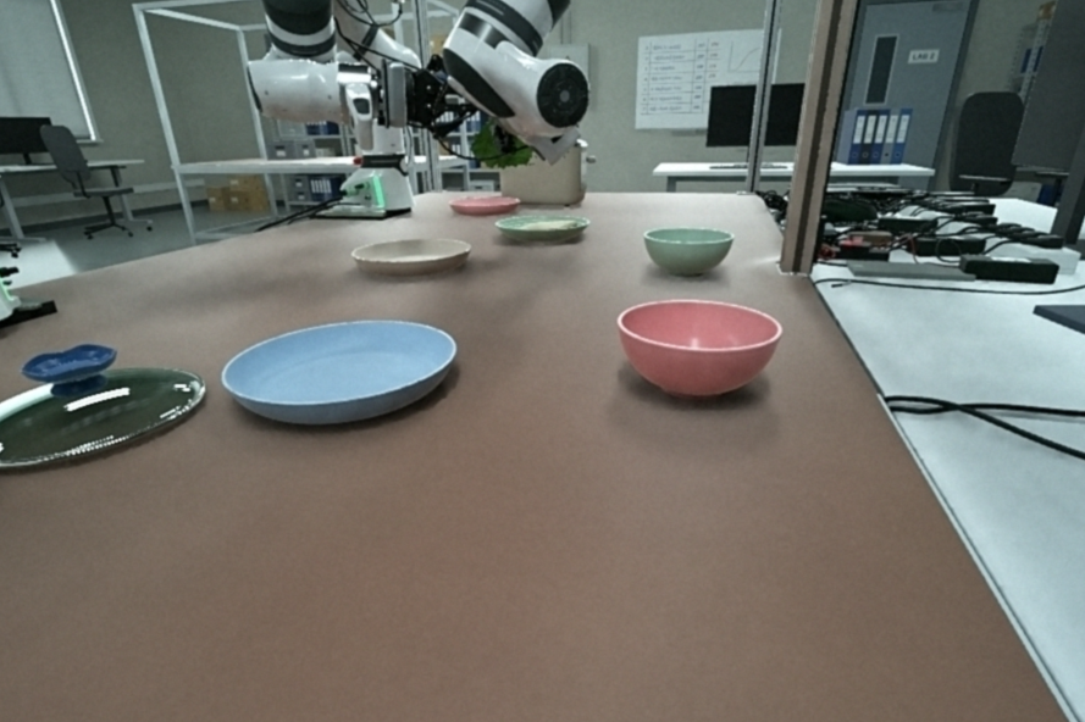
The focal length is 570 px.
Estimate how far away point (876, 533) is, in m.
0.323
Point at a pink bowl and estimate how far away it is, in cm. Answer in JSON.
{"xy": [741, 338], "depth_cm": 52.4}
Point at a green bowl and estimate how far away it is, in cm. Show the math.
Location: (671, 244)
Edge pixels: (647, 252), (728, 252)
Size in the image = 728 − 647 = 81 px
Physical size ≈ 11.8 cm
Distance from the camera = focal length × physical size ÷ size in the image = 570 × 11.8 ÷ 81 = 83.0 cm
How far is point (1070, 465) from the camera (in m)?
0.393
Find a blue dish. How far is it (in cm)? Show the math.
Location: (343, 384)
Edge pixels: (227, 389), (453, 356)
Size in the image = √((453 − 227)² + (389 − 356)²) = 228 px
Physical size ≈ 19.3 cm
Distance from the camera = focal length × physical size ÷ size in the image = 570 × 19.3 ÷ 228 = 48.2 cm
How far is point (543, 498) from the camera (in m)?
0.360
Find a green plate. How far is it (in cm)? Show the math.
Location: (542, 234)
Edge pixels: (499, 229), (584, 229)
Size in the image = 584 − 499 = 85 px
Physical size ≈ 17.5 cm
Distance from the camera = focal length × physical size ÷ size in the image = 570 × 17.5 ÷ 85 = 117.4 cm
